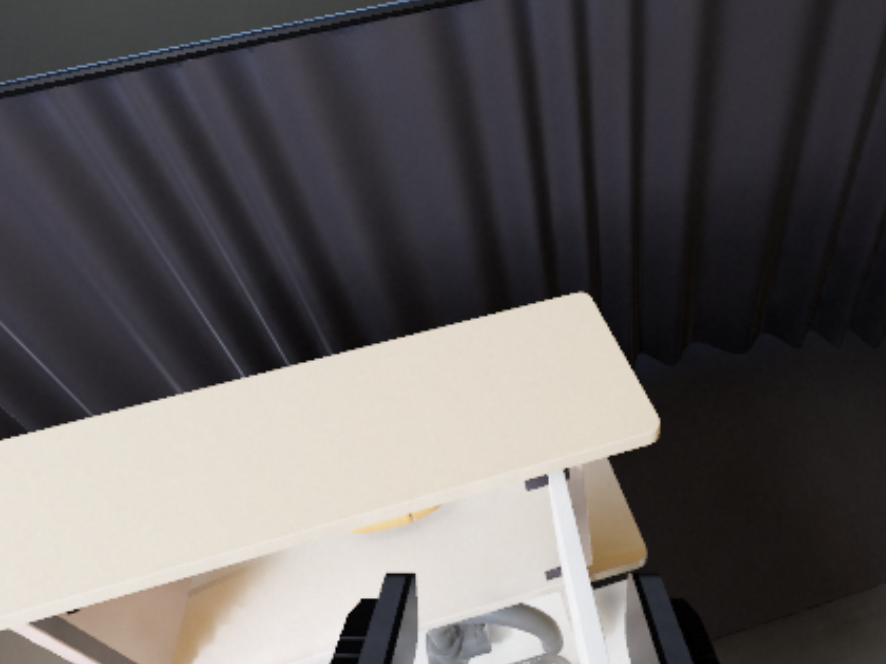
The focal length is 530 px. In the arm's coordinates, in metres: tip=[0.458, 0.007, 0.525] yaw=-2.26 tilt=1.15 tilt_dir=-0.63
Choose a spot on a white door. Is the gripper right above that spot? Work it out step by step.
White door: pixel (589, 629)
Going straight down, the gripper lands: below the picture
Offset right in the picture ≈ 0.015 m
Offset up in the picture ≈ 0.033 m
Picture right, in the arm's axes = (cos(yaw), sin(yaw)) = (cos(-2.26), sin(-2.26)) = (-0.636, -0.772)
Picture up, in the arm's axes = (-sin(yaw), cos(yaw)) = (0.772, -0.636)
Move = offset right · picture right + offset up · picture up = 0.015 · (-0.636, -0.772) + 0.033 · (0.772, -0.636) = (0.016, -0.033) m
Target = tip + move = (0.458, 0.007) + (0.016, -0.033) = (0.474, -0.026) m
Length of the move = √(0.016² + (-0.033)²) = 0.037 m
Lined up (within 0.02 m)? 0.037 ≥ 0.02, so no
